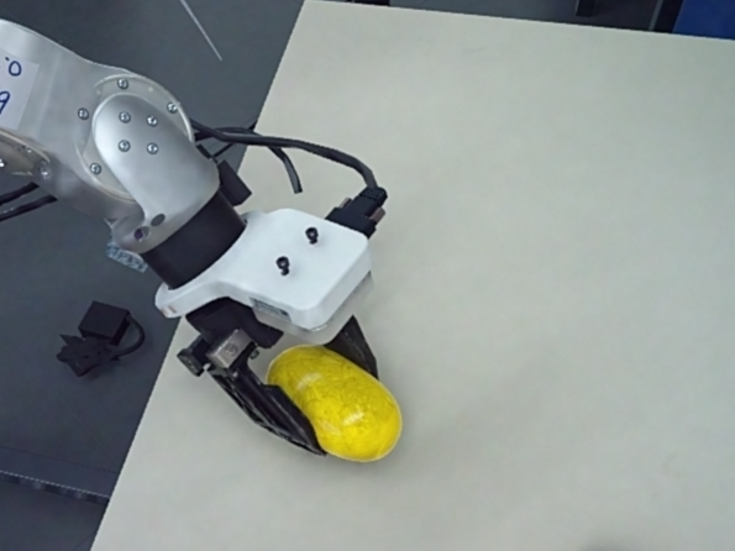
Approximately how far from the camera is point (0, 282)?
1451 millimetres

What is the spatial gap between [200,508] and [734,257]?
346 millimetres

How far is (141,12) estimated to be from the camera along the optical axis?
1922 millimetres

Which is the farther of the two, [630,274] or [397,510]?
[630,274]

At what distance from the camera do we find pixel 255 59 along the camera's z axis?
1.81 meters

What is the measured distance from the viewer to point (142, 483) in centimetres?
41.3

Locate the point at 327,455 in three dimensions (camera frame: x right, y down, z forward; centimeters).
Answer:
(-2.1, 9.5, 42.3)

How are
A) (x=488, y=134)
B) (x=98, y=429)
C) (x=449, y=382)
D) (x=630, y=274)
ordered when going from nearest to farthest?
(x=449, y=382) → (x=630, y=274) → (x=488, y=134) → (x=98, y=429)

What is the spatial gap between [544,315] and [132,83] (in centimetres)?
26.4

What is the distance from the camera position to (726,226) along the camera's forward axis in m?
0.51

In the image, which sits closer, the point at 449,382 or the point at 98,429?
the point at 449,382

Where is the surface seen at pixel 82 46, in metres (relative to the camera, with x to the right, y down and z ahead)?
(-0.661, -0.531, 1.851)

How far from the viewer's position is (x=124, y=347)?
4.483 ft

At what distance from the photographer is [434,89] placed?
1.942ft

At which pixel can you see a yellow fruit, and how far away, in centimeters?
(345, 395), 39.5 centimeters

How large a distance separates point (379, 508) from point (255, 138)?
0.654 feet

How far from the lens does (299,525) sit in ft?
1.31

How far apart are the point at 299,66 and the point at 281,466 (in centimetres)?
32.1
